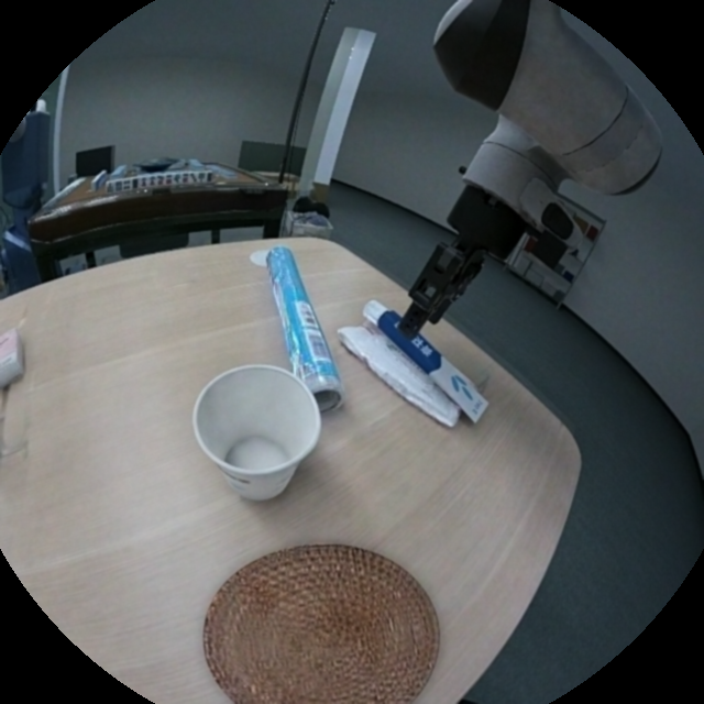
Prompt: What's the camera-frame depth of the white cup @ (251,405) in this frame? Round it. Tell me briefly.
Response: The scene depth at the white cup @ (251,405) is 7 inches.

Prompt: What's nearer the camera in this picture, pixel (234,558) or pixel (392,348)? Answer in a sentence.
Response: In the comparison between pixel (234,558) and pixel (392,348), the closer to the camera is pixel (234,558).

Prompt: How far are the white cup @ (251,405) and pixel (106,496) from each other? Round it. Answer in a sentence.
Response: Going straight from the white cup @ (251,405) to pixel (106,496) covers 6 inches.

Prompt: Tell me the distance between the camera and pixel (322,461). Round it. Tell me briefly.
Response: Pixel (322,461) lies at roughly 9 inches from the camera.

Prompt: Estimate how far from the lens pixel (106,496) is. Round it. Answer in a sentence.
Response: As far as I can tell, pixel (106,496) is 5 inches from the camera.

